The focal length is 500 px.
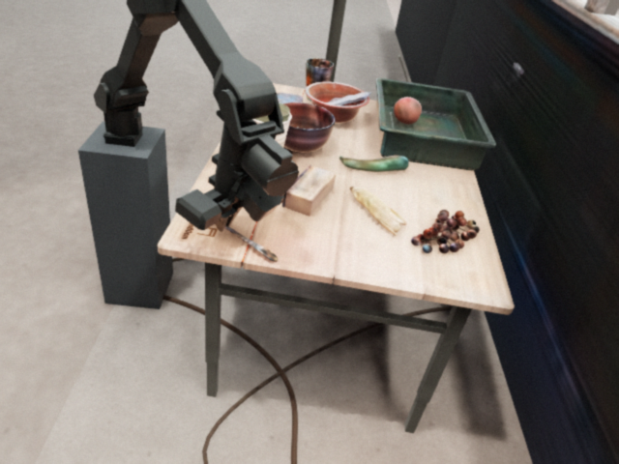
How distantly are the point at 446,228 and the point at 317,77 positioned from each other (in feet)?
1.961

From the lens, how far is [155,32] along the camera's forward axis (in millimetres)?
826

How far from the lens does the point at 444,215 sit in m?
0.924

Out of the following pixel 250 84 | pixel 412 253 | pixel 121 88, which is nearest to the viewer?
pixel 250 84

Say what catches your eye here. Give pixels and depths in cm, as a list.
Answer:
- metal utensil [261, 250]: 81.5 cm
- curved green vegetable [383, 162]: 107.6 cm
- dark red grapes [431, 233]: 87.5 cm
- block eraser [319, 188]: 94.0 cm

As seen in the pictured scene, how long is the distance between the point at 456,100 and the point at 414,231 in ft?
1.947

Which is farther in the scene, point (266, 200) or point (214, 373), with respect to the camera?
point (214, 373)

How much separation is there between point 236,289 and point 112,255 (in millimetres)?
433

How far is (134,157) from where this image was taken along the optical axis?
1.023 meters

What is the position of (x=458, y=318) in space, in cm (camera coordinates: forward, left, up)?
(87.5, -26.2, -15.2)

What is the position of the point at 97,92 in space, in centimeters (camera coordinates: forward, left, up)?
(99.0, 42.1, 27.7)

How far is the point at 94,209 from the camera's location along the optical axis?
110.5 centimetres

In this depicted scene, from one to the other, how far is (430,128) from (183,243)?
76.4cm

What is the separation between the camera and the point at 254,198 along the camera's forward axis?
0.747 meters

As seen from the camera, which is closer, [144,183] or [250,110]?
[250,110]

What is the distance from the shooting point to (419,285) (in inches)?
31.92

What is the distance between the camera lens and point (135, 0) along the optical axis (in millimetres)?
747

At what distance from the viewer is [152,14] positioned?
2.503 feet
